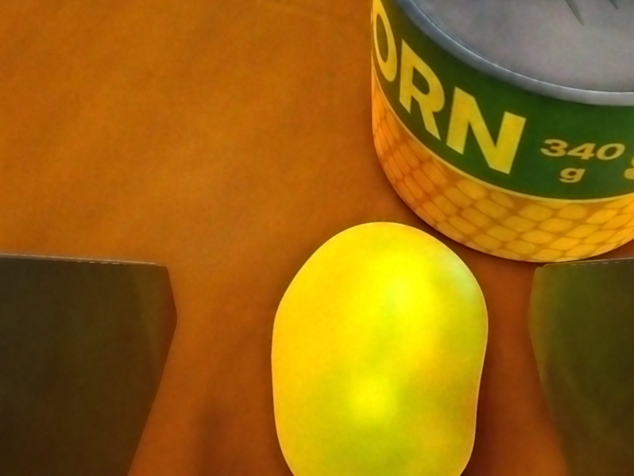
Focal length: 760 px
If we only count the gripper's forward direction, how far is the spot at column 186, row 168 from the fingertips? (Unit: centimetres) Reply in plain English.
4.4 cm.
If we only count the gripper's forward direction, how far is the spot at column 157, row 10 from the fingertips? (Unit: centimetres) Reply in plain English.
8.3 cm.
If we only count the gripper's forward direction, how far is the spot at column 591, row 246 from the fingertips? (Unit: centimetres) Reply in plain English.
2.2 cm.
gripper has to go right for the spot at column 591, row 246? (yes/no)
Yes
Find the left/right offset of the spot at column 157, row 10 relative to the tips of the gripper. (Unit: centimetres) Reply in plain English.
Close to 4.7 cm left.
How far laterally do the gripper fingers have to travel to be aligned with the spot at column 186, row 168? (Unit: centimetres) Reply in plain English.
Just about 3.5 cm left.
